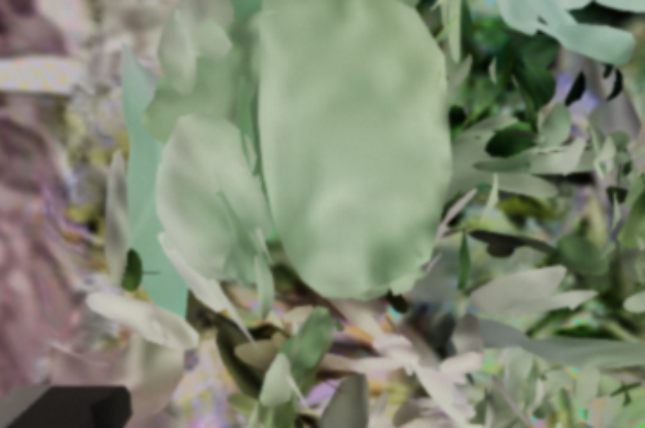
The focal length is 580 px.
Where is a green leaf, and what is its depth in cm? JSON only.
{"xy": [382, 78], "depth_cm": 16.2}
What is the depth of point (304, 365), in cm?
15.1
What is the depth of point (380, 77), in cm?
16.2
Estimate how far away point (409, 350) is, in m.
0.198
